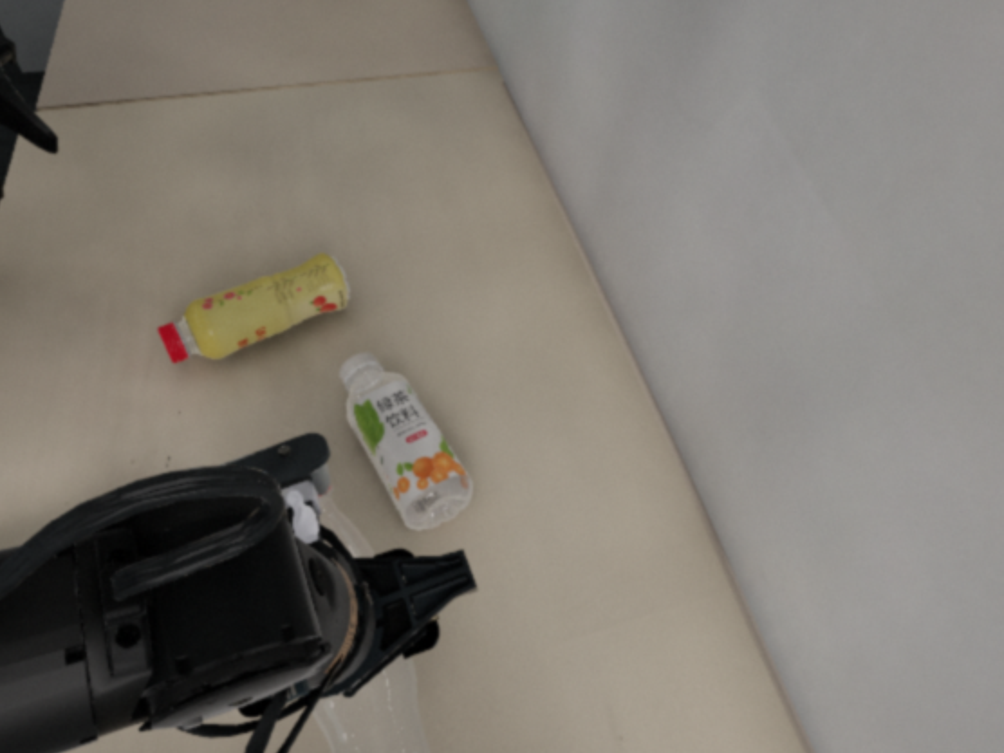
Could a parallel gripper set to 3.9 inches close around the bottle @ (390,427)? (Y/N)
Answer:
Y
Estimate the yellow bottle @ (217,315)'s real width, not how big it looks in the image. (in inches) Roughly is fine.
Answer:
2
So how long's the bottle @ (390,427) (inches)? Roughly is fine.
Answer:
6
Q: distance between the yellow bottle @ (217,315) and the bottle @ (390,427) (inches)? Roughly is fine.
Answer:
8
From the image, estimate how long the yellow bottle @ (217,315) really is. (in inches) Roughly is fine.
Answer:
7
